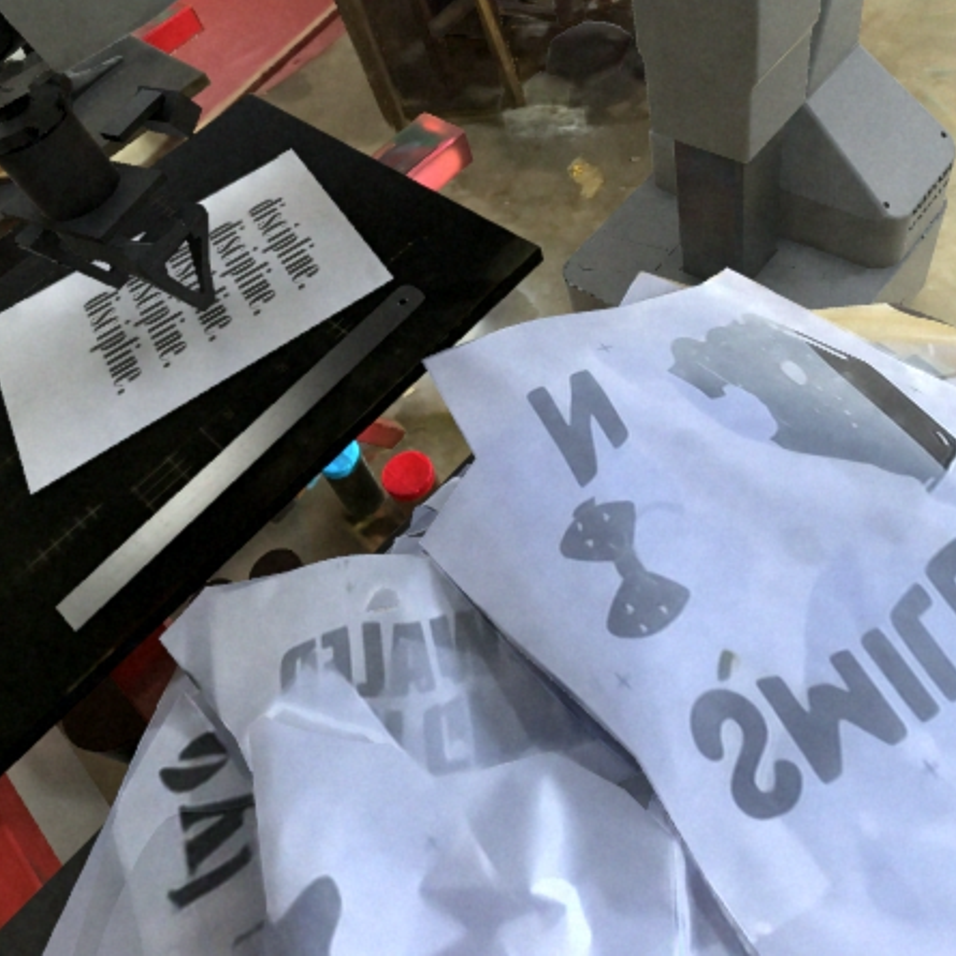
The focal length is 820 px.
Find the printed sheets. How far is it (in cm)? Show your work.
Pixel: (389, 688)
Endpoints: (399, 749), (404, 554)
Size in pixels = √((404 - 399)² + (749 - 554)²) = 195 px
Actual size ≈ 9.0 cm
Depth = focal length · actual size / size in pixels = 820 · 9.0 / 195 = 37.8 cm
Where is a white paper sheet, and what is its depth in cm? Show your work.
Pixel: (123, 344)
Endpoints: (6, 409), (340, 210)
Size in pixels = √((340 - 6)² + (409 - 210)²) = 389 px
Actual size ≈ 29.8 cm
Depth = focal length · actual size / size in pixels = 820 · 29.8 / 389 = 62.8 cm
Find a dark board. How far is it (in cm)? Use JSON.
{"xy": [37, 914], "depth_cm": 42.4}
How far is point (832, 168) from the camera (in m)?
1.276
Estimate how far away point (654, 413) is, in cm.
41.8
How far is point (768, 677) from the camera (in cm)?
36.6
